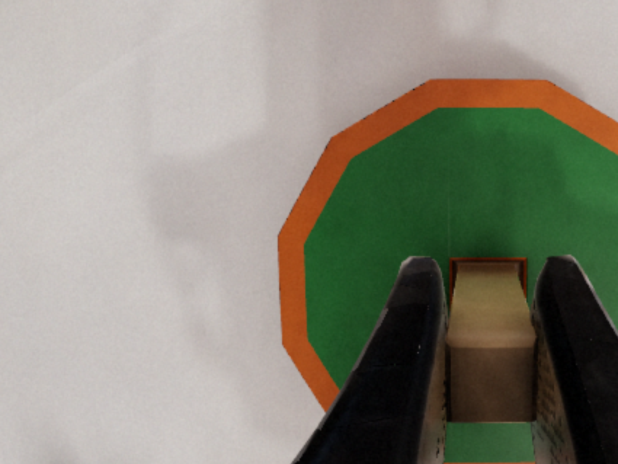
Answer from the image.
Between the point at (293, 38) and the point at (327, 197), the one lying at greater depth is the point at (293, 38).
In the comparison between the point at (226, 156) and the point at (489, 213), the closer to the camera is the point at (489, 213).
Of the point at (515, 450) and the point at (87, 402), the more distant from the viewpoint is the point at (87, 402).
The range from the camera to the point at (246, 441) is 8 inches.
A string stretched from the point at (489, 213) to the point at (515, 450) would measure 2 inches.
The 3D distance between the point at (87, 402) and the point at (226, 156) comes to 4 inches.
